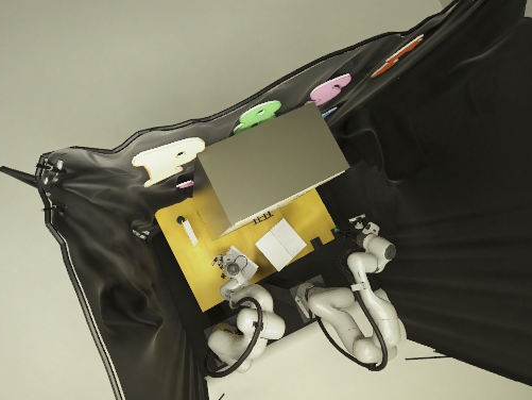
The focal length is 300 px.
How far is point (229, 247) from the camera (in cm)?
216.7
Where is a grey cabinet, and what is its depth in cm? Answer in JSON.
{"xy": [263, 168], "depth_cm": 116.3}
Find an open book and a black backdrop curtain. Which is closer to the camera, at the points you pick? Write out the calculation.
Open book: pixel (282, 240), depth ≈ 219.4 cm
Black backdrop curtain: pixel (132, 344), depth ≈ 95.5 cm
Compare the depths: 95.5 < 219.4
Closer to the camera: black backdrop curtain
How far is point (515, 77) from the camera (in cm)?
134.1
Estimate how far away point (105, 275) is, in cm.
102.0
